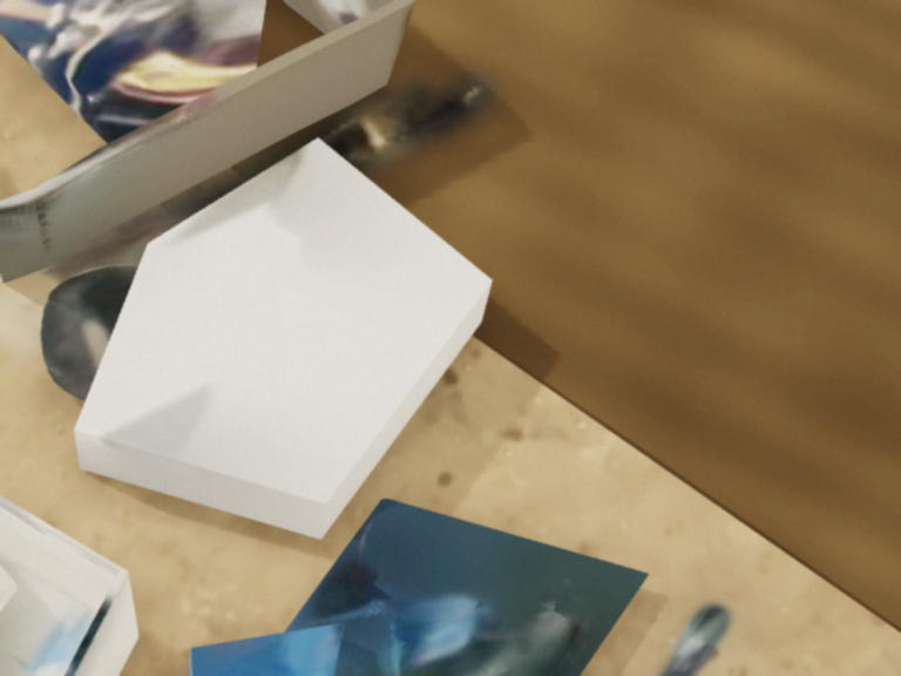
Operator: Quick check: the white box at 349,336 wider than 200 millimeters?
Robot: no
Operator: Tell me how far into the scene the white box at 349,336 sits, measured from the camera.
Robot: 638 millimeters.
